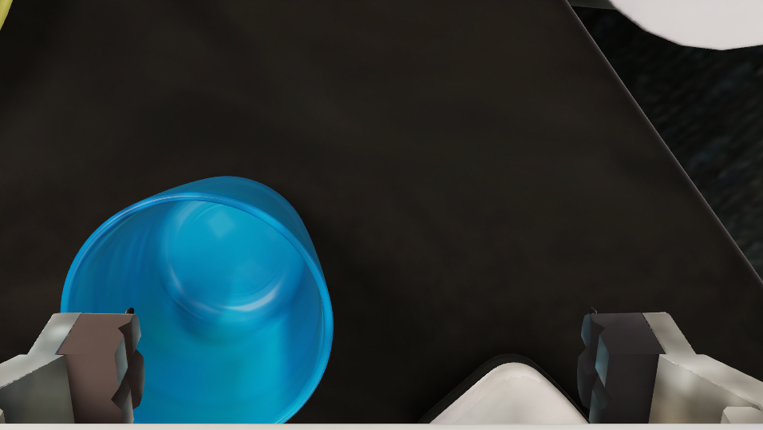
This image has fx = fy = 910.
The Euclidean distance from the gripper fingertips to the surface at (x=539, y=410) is 0.173 metres.
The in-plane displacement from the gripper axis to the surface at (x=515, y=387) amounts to 0.056 metres to the right and 0.092 metres down.
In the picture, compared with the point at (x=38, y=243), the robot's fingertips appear lower.
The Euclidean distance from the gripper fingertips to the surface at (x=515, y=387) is 0.167 metres.
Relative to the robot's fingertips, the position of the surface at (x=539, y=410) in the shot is lower.
